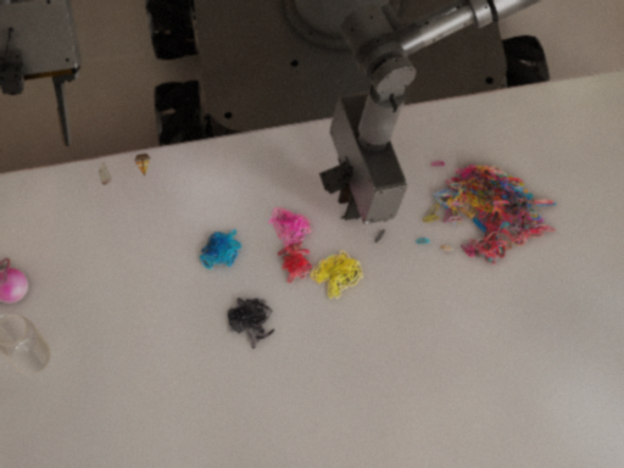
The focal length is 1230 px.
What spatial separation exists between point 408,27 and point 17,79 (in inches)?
17.89

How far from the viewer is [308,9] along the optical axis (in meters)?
1.95

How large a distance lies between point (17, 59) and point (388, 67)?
428 millimetres

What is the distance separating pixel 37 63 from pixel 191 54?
83.2 centimetres

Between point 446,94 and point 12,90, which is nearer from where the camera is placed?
point 12,90

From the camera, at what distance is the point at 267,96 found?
1952 mm

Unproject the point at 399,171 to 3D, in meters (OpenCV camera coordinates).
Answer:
(0.109, -0.078, 1.528)

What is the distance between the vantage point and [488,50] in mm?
1974

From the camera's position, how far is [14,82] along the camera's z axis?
54.92 inches

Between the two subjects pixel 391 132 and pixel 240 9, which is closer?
pixel 391 132

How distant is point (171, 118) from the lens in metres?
2.06

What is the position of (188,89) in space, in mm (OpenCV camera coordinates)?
(-212, -247, 2098)

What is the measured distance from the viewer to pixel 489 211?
5.592 feet

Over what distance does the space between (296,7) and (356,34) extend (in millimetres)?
589

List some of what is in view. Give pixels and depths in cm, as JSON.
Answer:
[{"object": "clear container", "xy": [21, 351], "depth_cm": 155.0}, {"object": "pink dome", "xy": [17, 288], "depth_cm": 166.4}]

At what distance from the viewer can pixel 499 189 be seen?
5.605ft

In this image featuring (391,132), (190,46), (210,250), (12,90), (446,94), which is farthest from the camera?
(190,46)

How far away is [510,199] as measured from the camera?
1.70 meters
